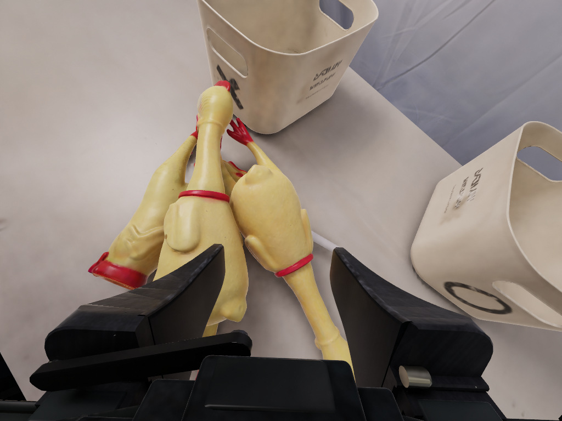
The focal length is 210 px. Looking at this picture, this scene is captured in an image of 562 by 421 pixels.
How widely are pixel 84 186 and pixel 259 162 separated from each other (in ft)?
0.762

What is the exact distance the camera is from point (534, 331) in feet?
1.095

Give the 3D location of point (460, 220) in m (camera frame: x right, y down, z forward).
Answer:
(0.225, 0.013, 0.267)

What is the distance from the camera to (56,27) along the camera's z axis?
36.8 centimetres

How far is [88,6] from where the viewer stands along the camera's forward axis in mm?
403

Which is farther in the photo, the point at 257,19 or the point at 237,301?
the point at 257,19

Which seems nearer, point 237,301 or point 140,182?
point 237,301

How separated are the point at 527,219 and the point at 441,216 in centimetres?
19.9

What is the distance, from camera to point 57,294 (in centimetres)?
23.2

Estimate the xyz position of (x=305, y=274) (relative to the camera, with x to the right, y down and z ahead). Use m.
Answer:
(0.026, 0.069, 0.229)

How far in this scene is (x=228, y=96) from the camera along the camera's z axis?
0.803 feet

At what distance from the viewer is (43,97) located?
1.032 ft

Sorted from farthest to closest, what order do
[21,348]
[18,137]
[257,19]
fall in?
[257,19] > [18,137] > [21,348]

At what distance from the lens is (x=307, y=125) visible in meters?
0.401

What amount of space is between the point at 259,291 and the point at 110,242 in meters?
0.194

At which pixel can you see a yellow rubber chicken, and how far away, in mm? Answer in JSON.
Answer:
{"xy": [290, 254], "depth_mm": 223}

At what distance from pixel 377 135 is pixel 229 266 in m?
0.399

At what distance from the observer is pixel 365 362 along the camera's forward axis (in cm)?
7.5
